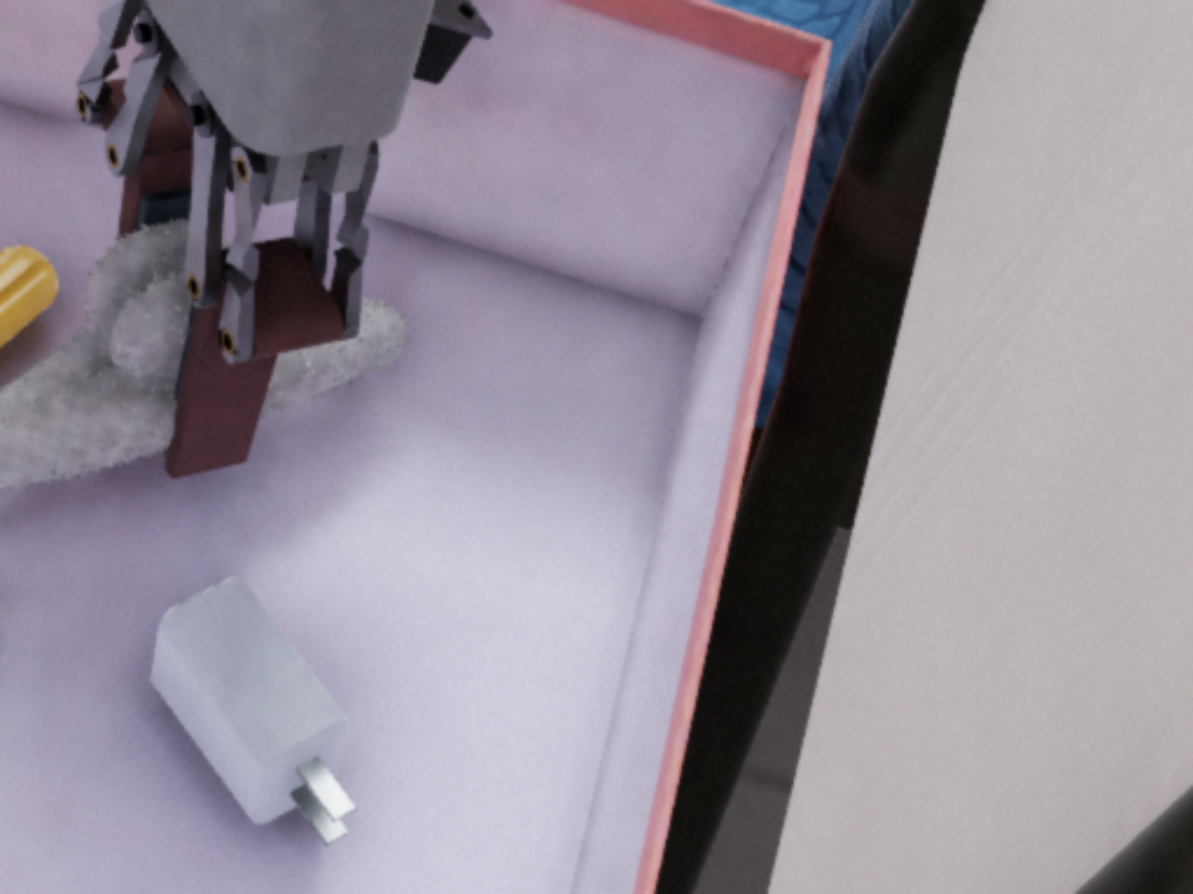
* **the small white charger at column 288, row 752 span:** 6.7 centimetres
